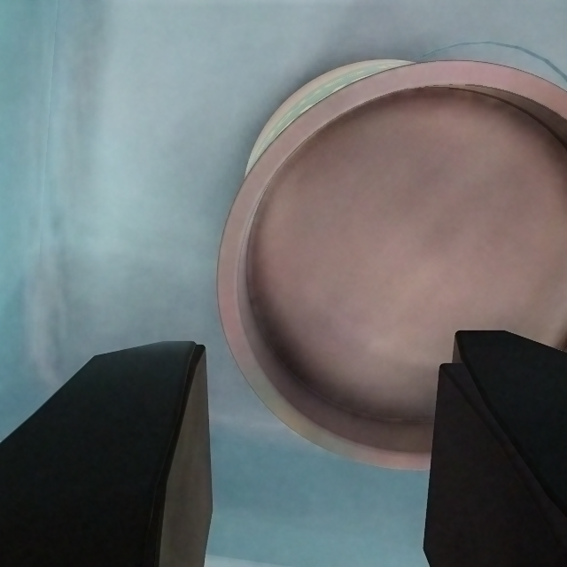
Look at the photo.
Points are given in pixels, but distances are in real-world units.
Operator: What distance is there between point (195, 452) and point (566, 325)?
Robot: Around 7.6 cm.
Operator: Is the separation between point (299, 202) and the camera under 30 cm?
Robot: Yes.
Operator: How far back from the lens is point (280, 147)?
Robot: Around 9.2 cm.
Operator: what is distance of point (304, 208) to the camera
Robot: Around 10.5 cm.
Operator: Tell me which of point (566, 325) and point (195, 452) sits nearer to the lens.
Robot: Point (195, 452).
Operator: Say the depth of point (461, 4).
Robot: Around 13.9 cm.
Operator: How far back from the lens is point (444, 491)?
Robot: Around 6.4 cm.
